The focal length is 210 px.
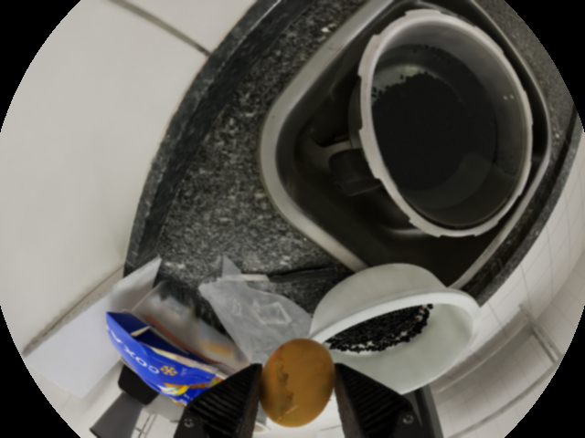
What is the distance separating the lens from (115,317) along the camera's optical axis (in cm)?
17.3

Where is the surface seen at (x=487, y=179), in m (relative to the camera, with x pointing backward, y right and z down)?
(-0.257, 0.351, -0.071)

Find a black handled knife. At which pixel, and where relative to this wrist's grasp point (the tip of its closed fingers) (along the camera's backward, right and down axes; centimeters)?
[289, 274], offset (-15.4, -0.7, -1.8)

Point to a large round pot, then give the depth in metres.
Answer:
(415, 141), 0.267 metres

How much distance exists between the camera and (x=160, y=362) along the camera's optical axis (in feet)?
0.61

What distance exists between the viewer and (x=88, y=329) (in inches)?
6.17

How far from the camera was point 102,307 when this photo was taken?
0.585ft

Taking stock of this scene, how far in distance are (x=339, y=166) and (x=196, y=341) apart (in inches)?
12.41

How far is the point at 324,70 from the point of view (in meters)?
0.18

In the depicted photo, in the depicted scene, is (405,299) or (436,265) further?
(436,265)

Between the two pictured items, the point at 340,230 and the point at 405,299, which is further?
the point at 340,230

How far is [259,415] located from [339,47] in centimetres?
74.9

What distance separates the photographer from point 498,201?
215 mm

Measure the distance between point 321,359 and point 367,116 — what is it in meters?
0.22

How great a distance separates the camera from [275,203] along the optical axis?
0.24 metres

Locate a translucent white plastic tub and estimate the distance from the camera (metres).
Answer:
(185, 325), 0.260 metres

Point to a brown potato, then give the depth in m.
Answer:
(306,382), 0.078 m

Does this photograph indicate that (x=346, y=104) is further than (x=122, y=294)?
Yes

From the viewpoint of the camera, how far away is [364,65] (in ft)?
0.57

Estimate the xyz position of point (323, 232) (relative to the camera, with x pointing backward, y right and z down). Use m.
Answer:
(-0.245, 0.036, 0.016)

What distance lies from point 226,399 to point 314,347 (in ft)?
0.18

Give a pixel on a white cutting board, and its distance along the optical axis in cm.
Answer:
(89,325), 15.7 cm
